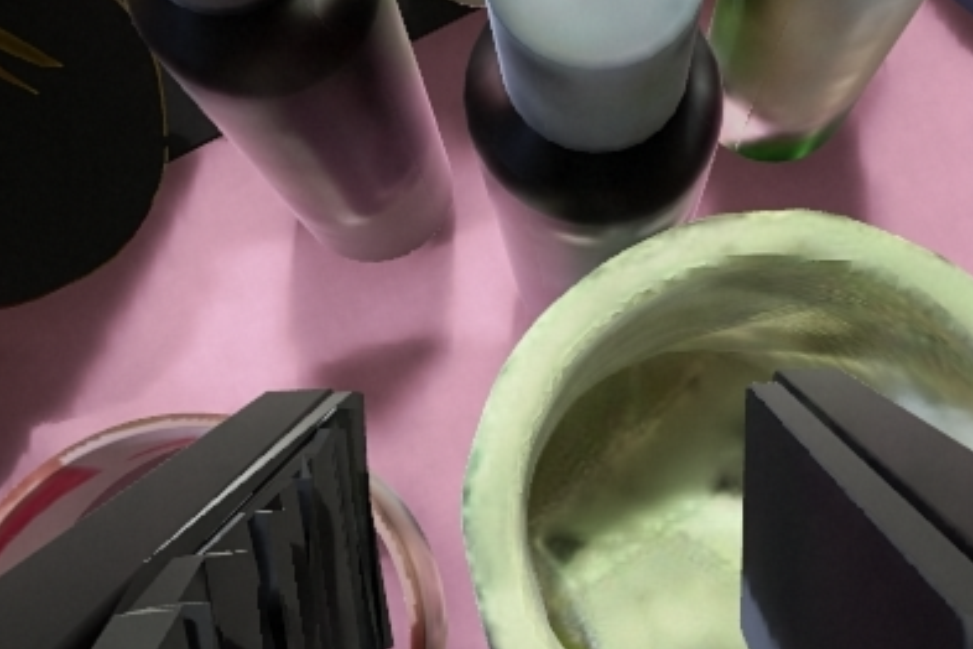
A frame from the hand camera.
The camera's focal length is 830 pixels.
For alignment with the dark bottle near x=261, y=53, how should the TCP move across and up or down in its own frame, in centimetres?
Left by 3.5 centimetres, then up by 4.7 centimetres.
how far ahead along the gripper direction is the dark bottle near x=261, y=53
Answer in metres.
0.032 metres.
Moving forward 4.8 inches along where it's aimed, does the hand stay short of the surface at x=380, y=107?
Nope.
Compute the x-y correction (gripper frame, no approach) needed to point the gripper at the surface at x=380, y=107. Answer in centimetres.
Left by 2.5 centimetres, then up by 4.2 centimetres.
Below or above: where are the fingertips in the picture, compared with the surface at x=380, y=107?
Below.
